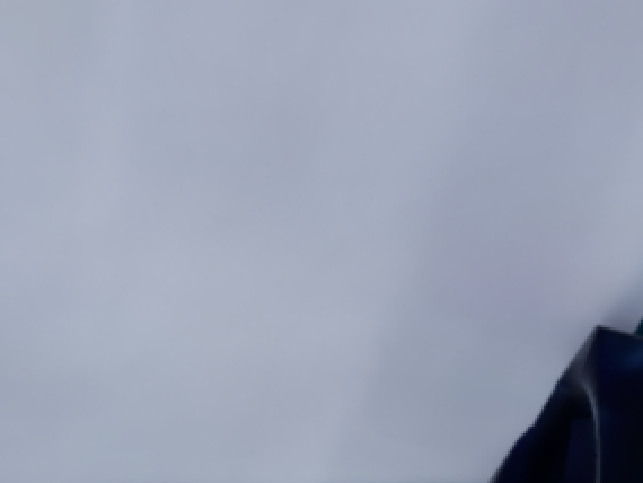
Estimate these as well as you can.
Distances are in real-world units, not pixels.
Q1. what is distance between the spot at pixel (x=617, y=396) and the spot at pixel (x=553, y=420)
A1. 0.068 m.

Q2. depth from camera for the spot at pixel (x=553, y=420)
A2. 0.521 m.

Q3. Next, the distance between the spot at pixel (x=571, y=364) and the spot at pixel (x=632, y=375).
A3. 0.033 m.

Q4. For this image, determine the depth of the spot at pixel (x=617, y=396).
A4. 0.455 m.

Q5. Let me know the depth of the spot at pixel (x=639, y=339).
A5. 0.473 m.

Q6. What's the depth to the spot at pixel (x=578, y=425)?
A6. 0.501 m.

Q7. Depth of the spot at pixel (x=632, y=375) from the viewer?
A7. 0.462 m.

